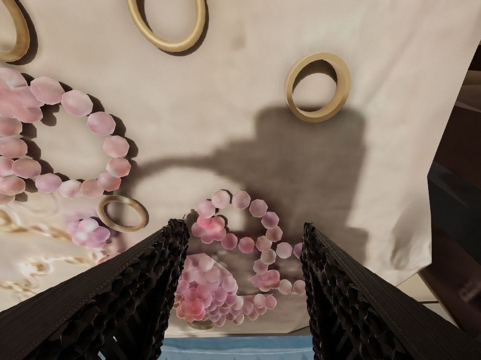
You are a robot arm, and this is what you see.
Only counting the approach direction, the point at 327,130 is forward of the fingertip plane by 0.01m.
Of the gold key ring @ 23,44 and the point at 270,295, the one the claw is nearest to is the point at 270,295.
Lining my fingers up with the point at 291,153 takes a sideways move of 0.02m right.
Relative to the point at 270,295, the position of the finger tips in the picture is higher.
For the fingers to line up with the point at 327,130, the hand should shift 0.03m right.
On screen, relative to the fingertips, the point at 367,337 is lower.
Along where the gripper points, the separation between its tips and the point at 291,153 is 0.01m.
